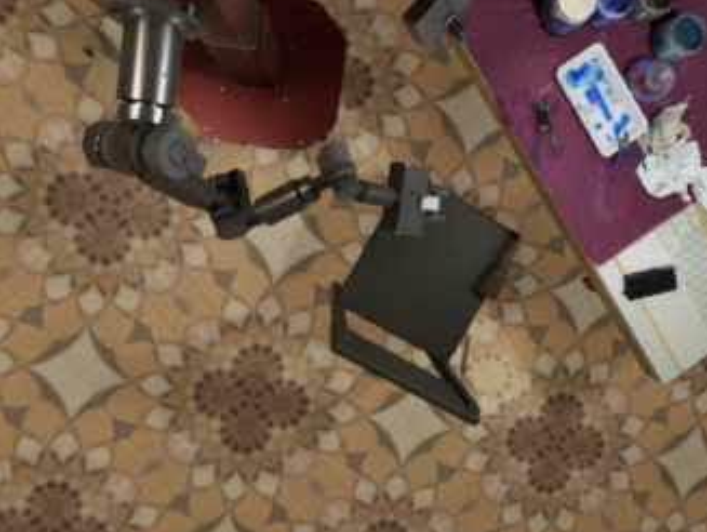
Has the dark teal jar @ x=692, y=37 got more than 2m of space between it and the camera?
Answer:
Nope
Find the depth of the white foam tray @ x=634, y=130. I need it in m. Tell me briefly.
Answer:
1.5m.
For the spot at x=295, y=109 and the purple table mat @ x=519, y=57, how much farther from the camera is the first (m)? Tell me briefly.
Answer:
Looks like 0.5m.
